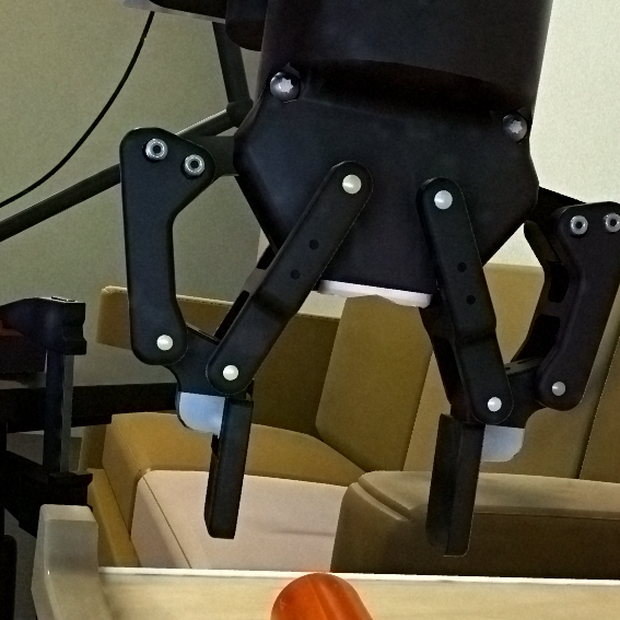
The z-distance from the camera to the surface at x=546, y=573 is 61.3 cm.
The picture puts the surface at x=36, y=308 at a depth of 54.3 cm.
Along the camera's viewing axis, the surface at x=530, y=170 is 28.2 cm out.
Comparing how far the surface at x=451, y=305 and the surface at x=395, y=365 are from the camera, the nearer is the surface at x=451, y=305.
Between the surface at x=556, y=254 and the surface at x=389, y=430, the one that lies farther from the camera is the surface at x=389, y=430.
The distance from the surface at x=389, y=430 to the surface at x=36, y=308 is 154.3 cm.
